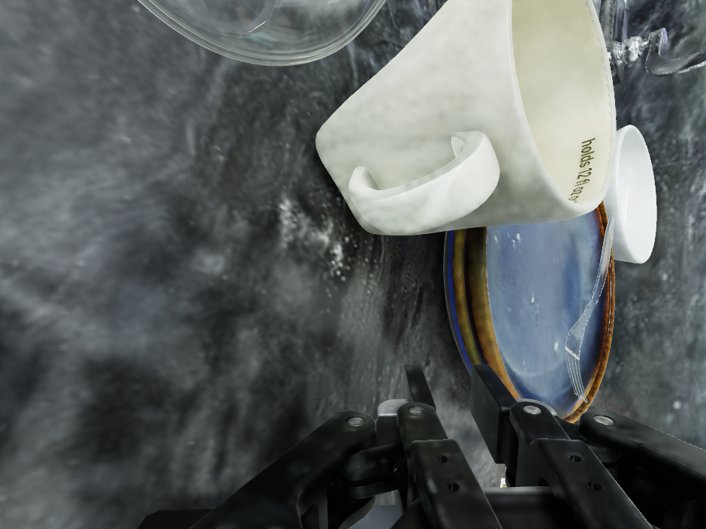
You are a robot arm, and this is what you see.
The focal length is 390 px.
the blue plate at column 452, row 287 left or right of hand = Right.
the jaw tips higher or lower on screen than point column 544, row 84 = Lower.
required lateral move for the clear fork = Right.
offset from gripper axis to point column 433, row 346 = 0.4 in to the right, 0.5 in down.
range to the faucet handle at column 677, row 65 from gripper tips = 17.5 in.
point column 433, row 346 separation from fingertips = 3.6 in.
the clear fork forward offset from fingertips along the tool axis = 6.2 in.
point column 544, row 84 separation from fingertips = 5.8 in.
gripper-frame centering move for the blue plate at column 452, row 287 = 0.7 in to the right, 1.1 in up.
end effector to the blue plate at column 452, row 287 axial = 3.0 in.
